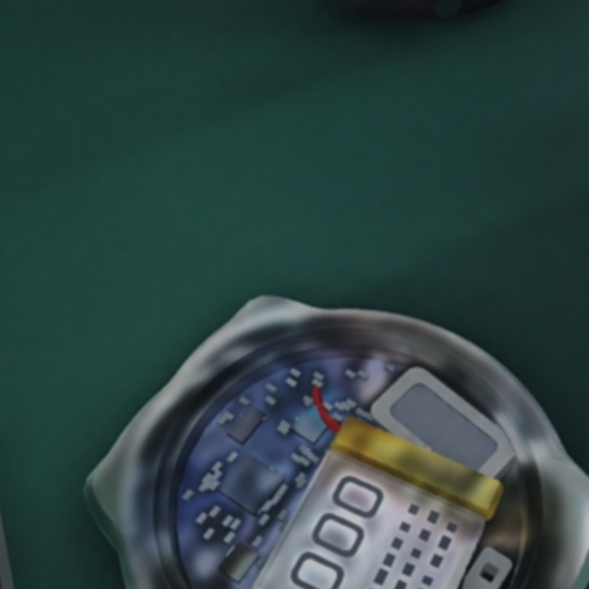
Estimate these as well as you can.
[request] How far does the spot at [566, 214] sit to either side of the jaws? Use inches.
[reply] 1 right
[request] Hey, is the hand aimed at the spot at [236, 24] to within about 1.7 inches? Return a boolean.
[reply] true
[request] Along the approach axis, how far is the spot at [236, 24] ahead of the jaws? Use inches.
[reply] 3
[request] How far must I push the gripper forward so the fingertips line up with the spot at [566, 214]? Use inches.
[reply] 2
